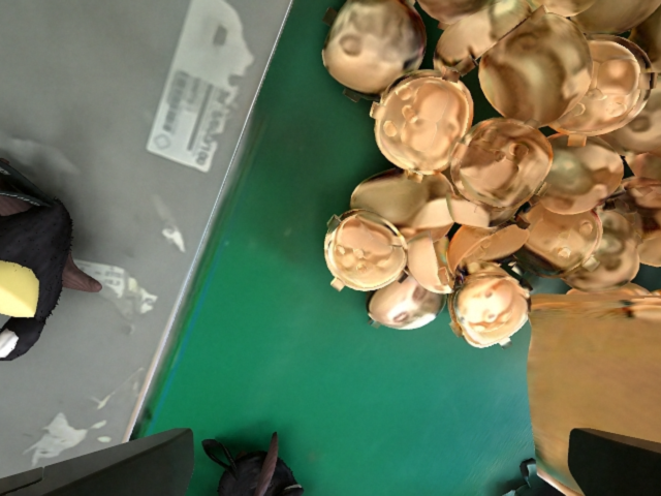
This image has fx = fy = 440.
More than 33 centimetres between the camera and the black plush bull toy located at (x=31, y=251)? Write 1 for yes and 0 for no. 0
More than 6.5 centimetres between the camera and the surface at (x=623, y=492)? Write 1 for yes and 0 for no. 1
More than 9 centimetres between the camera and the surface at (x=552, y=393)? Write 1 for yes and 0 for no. 1
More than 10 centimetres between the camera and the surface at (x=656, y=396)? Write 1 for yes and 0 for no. 1
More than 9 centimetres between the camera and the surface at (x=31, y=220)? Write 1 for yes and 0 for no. 1
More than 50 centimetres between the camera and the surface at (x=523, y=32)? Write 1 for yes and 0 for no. 0
